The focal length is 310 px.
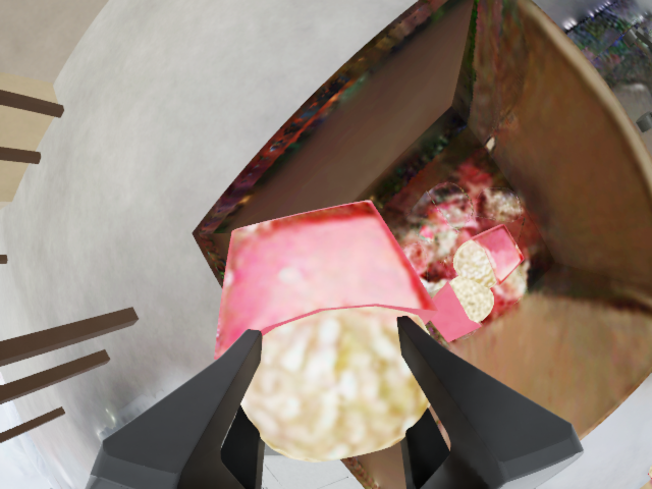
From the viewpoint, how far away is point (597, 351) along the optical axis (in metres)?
0.174

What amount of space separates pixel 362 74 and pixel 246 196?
4.39 inches

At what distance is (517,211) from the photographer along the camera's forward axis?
0.375 meters

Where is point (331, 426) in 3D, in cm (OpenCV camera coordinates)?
(0.2, 5.4, 8.2)

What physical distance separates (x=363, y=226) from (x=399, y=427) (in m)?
0.070

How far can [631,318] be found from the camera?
0.161 metres

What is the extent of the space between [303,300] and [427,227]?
356 millimetres

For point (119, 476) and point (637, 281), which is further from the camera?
point (637, 281)

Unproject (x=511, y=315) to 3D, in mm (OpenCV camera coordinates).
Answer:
(257, 98, 369)

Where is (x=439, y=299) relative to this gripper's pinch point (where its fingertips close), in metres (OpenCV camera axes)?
(0.150, 0.043, 0.277)

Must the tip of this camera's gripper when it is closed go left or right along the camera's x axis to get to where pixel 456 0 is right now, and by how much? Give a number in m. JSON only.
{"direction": "right", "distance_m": 0.093}

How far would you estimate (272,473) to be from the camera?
0.360 metres

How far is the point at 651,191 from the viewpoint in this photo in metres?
0.119

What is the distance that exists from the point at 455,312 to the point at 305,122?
1.045 ft

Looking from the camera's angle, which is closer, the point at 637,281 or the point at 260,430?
the point at 260,430

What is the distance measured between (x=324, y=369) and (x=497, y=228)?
363mm

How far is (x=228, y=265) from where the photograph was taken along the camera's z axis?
4.33 inches

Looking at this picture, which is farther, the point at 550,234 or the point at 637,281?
the point at 550,234

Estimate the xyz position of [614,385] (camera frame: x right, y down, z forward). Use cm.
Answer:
(20.1, 9.8, 13.2)

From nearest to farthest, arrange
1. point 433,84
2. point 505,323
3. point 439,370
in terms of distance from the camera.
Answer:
1. point 439,370
2. point 433,84
3. point 505,323

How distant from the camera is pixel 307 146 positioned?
0.209 meters

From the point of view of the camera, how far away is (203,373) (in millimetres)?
68

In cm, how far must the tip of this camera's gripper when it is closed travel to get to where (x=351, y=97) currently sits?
15.4

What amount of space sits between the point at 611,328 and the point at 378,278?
9.61 inches

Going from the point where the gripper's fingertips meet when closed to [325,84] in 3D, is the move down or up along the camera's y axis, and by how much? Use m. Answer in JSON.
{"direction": "up", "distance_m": 0.124}

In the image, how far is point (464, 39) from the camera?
8.94 inches

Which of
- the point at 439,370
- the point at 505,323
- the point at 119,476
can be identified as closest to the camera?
the point at 119,476
